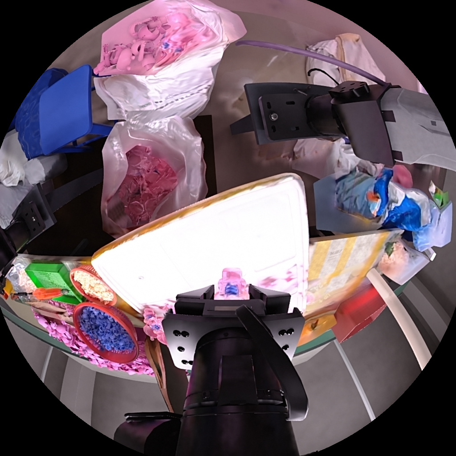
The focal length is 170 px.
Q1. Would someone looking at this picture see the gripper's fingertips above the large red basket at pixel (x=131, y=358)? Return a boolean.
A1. true

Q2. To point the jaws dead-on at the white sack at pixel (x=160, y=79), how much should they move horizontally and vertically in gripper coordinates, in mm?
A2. left: 136, up: 357

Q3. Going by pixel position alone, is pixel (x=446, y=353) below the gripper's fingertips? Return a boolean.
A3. true

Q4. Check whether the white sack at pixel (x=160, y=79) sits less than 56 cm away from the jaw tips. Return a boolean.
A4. true

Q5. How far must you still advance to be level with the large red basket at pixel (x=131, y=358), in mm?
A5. 73

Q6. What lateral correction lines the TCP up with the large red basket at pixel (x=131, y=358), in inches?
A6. left: 11.6

